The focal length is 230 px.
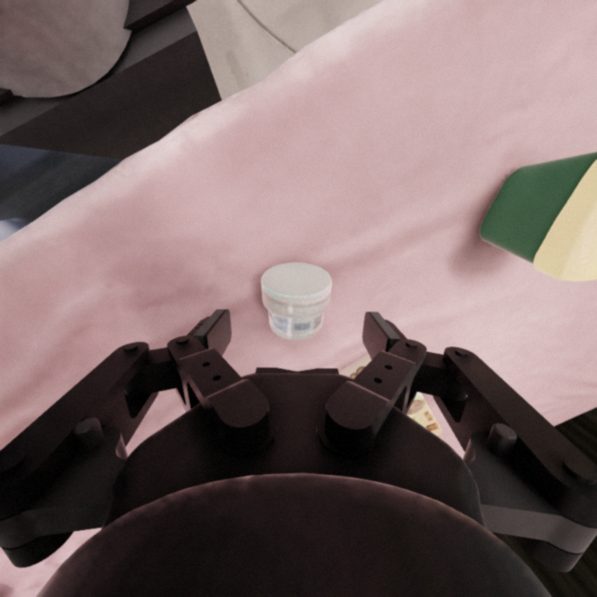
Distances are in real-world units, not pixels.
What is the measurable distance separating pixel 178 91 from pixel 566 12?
11.24 inches

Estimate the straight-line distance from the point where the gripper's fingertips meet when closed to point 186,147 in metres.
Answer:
0.137

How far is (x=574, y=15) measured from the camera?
0.160 m

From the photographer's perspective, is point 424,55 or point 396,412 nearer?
point 396,412

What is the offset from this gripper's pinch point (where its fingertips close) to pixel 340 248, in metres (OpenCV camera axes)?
(0.038, -0.060, 0.054)

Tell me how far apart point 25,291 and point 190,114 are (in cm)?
22.7

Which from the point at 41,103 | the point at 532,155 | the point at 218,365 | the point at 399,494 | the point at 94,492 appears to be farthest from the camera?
the point at 532,155

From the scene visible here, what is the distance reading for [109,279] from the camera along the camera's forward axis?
18.3 cm

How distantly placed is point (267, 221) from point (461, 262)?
0.672 ft

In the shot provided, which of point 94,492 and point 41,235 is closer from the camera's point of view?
point 94,492

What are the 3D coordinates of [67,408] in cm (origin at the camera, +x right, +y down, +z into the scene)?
(-6.5, 3.1, 6.5)

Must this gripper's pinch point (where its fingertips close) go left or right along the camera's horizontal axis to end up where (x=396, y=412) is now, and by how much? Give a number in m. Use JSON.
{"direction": "right", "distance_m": 0.030}

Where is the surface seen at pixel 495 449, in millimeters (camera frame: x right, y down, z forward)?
(53, 41, 62)

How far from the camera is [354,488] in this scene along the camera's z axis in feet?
0.082

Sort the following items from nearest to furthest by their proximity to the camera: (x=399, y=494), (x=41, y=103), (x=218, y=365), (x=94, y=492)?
1. (x=399, y=494)
2. (x=94, y=492)
3. (x=218, y=365)
4. (x=41, y=103)

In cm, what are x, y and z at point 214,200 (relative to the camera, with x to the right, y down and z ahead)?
(-6.2, -7.3, 17.1)

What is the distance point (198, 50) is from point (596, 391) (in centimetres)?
78.7

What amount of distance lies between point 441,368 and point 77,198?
239mm

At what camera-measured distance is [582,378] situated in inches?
16.14

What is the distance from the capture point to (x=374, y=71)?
0.504 feet

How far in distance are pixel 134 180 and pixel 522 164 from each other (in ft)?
1.037

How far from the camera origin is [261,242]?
19.2 centimetres

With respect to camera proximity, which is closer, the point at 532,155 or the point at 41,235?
the point at 41,235

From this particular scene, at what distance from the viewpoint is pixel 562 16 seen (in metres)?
0.159

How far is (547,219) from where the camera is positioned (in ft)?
0.553

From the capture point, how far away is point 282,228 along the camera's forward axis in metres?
0.190

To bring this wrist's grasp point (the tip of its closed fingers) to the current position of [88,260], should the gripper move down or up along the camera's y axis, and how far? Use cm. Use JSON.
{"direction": "up", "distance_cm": 4.4}
